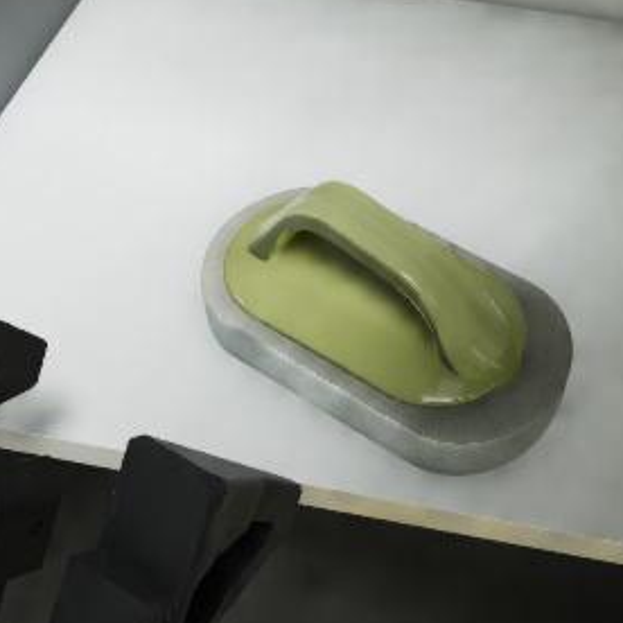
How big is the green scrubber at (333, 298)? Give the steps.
True size ≈ 13.9 cm
Opposite edges: (216, 234), (552, 418)
Size in the image = sqrt((552 - 216)^2 + (418 - 234)^2) = 383 px
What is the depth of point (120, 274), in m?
0.375
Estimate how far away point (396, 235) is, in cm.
31.7
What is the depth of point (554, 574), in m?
0.519
